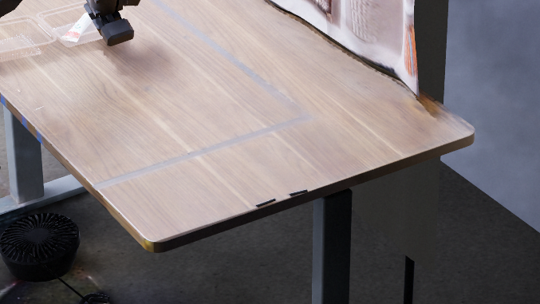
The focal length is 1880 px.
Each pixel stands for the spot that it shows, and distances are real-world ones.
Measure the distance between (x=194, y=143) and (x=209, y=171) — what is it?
10.7 centimetres

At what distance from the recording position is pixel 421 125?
374.1 centimetres

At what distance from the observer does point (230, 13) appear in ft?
13.61

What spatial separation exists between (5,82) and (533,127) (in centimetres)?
157.4

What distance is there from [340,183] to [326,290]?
260 millimetres

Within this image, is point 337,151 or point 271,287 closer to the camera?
point 337,151

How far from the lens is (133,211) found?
3478mm

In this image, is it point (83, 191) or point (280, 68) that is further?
point (83, 191)

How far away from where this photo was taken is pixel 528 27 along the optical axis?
4773 mm

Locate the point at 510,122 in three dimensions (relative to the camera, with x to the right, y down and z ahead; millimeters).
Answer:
(635, -78, 4941)

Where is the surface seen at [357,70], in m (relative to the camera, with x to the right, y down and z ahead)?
(0.184, -0.171, 3.931)

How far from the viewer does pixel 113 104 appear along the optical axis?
149.90 inches

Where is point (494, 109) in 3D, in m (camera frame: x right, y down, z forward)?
(0.599, -0.112, 4.986)

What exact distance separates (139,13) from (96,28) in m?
0.22

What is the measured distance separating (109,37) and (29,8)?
347 mm

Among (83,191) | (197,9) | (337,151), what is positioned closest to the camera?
(337,151)

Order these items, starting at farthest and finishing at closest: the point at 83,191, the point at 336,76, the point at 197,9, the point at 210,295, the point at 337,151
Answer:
1. the point at 83,191
2. the point at 210,295
3. the point at 197,9
4. the point at 336,76
5. the point at 337,151

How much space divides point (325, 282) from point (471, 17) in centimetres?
146.5

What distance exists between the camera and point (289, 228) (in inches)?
195.83

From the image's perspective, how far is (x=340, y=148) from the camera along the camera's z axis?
3.67 meters

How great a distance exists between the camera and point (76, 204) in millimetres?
5070

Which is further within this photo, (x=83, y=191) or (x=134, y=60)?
(x=83, y=191)

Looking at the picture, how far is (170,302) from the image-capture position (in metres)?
4.69
